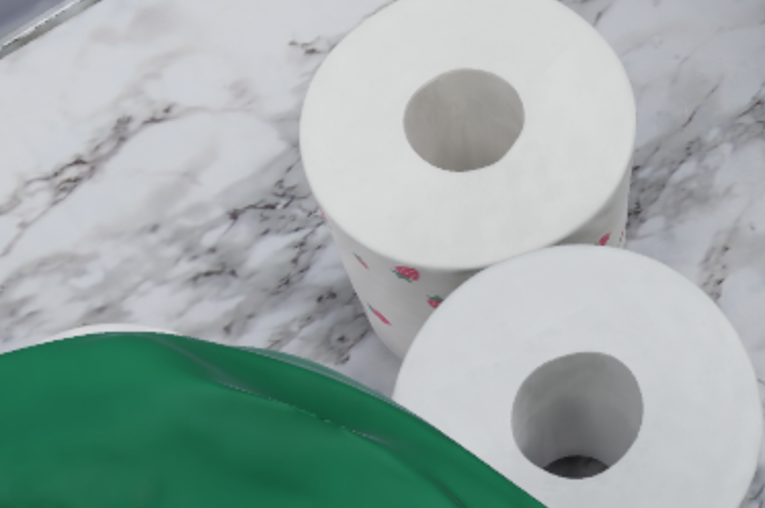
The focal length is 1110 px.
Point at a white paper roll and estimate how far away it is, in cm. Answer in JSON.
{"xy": [454, 144], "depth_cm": 41.8}
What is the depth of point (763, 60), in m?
0.503
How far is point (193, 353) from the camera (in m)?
0.135
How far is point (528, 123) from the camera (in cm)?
36.9
